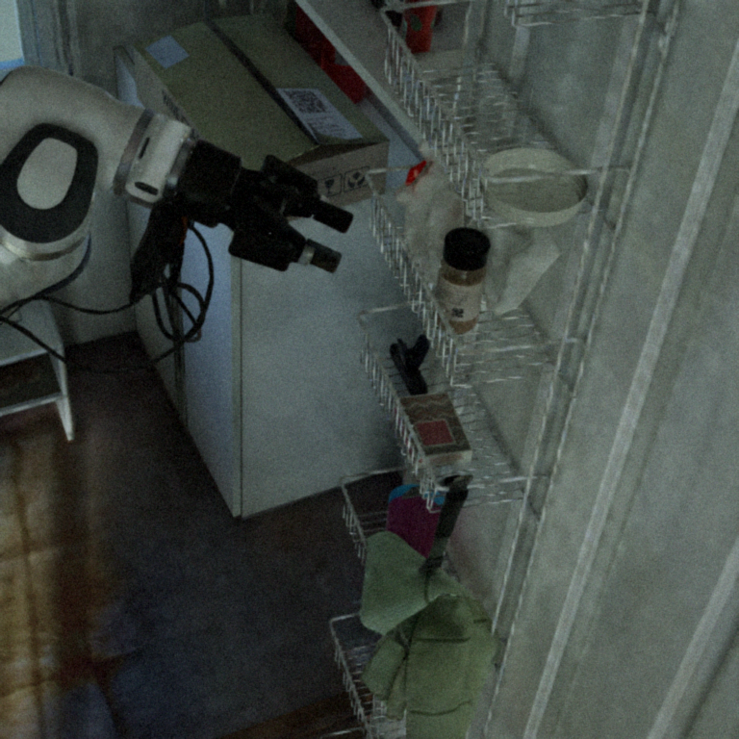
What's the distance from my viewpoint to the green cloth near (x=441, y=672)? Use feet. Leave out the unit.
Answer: 4.8
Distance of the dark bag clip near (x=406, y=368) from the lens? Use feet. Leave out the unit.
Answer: 4.7
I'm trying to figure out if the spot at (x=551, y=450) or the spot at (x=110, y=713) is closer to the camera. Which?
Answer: spot at (x=551, y=450)
